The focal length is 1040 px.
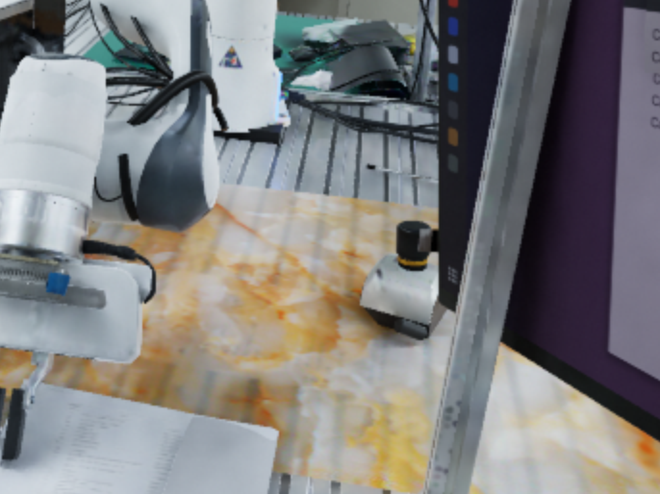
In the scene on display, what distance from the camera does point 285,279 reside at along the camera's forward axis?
1175 mm

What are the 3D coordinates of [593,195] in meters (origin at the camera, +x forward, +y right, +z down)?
(0.652, 0.154, -0.032)

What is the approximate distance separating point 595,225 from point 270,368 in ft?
1.409

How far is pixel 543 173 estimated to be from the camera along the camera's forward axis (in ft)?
2.265

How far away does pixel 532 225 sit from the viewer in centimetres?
71.2

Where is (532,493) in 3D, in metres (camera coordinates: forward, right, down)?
(0.890, 0.158, 0.197)

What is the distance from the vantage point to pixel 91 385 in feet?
3.070

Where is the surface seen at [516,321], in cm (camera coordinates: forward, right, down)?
(74.9, 12.5, 5.0)

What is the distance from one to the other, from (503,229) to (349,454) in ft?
0.948

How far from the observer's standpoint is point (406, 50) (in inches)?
87.99

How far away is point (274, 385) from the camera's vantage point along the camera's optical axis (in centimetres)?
97.8

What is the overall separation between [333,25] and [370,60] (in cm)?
36.6

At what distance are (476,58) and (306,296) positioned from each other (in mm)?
469

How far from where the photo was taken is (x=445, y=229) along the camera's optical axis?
2.655 feet

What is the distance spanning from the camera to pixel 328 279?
1.188 m

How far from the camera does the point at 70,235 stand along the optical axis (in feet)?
2.702
